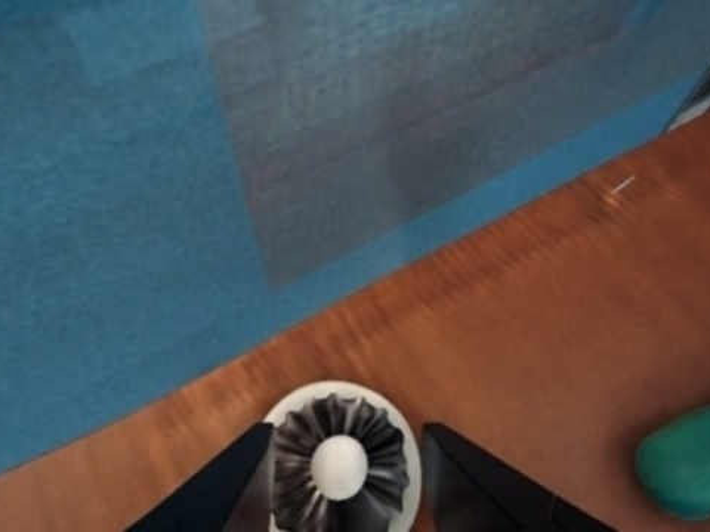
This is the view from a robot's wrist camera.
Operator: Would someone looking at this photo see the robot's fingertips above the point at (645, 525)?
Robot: yes
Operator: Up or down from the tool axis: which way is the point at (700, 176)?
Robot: up
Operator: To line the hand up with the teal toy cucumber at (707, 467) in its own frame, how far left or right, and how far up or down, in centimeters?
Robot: 9.5 centimeters to the right and 1.6 centimeters down
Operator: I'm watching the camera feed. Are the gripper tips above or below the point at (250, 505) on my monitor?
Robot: above
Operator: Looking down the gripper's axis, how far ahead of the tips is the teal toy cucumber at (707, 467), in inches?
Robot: 0.6 inches
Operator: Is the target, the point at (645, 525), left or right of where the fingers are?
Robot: right
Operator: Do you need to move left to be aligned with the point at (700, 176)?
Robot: no
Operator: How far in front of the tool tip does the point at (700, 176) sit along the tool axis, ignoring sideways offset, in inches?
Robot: 4.0 inches
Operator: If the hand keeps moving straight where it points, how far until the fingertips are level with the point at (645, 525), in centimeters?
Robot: 2.3 centimeters
